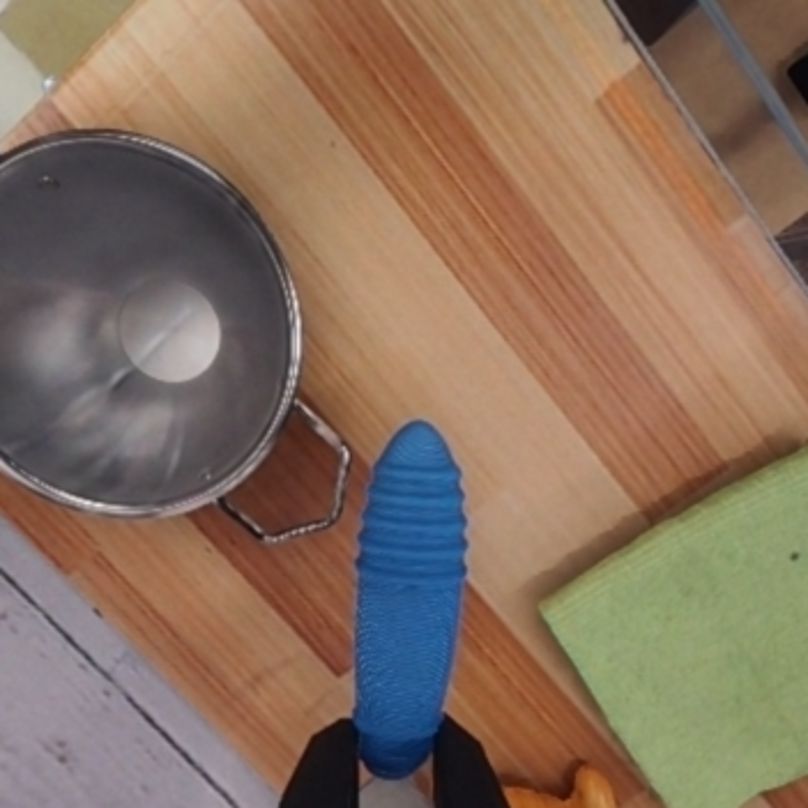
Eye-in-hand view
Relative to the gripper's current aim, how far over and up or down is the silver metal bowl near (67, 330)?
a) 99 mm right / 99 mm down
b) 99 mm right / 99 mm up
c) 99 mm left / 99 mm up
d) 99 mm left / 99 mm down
c
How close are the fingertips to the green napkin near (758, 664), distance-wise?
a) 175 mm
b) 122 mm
b
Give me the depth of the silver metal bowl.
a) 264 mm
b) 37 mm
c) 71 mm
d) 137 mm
d
